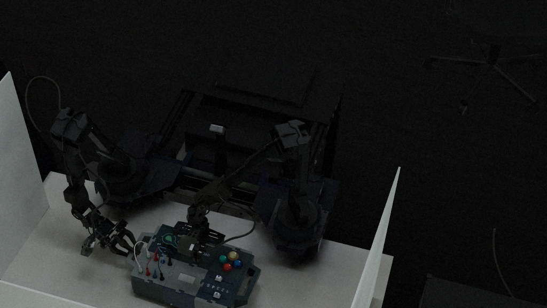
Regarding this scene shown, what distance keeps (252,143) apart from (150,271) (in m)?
0.651

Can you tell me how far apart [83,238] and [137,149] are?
331 millimetres

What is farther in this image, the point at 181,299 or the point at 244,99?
the point at 244,99

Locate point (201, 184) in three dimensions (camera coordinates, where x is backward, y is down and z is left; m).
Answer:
(-2.810, 0.102, 0.244)

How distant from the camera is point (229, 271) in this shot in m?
2.496

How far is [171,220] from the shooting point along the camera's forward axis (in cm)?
272.6

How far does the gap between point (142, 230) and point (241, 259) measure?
366 millimetres

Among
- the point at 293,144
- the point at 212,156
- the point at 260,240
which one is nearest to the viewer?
the point at 293,144

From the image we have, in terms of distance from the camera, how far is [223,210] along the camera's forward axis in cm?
287.9

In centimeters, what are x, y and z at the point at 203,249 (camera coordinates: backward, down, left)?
(-232.0, 26.6, 19.5)

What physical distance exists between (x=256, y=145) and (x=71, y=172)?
731mm

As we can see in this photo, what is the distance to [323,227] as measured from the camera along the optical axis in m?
2.595

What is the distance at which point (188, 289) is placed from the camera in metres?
2.451

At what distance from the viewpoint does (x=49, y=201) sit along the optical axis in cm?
275.6

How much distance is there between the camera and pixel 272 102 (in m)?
2.970

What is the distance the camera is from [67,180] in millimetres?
2440

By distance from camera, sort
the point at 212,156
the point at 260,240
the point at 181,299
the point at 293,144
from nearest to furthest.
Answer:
the point at 293,144
the point at 181,299
the point at 260,240
the point at 212,156

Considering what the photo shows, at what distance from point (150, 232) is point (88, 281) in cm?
23.7

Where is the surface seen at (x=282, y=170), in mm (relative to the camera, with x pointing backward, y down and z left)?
(-2905, 57, -31)

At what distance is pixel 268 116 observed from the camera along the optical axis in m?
3.013

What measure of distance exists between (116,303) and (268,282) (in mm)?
464

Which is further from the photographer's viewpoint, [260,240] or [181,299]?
[260,240]
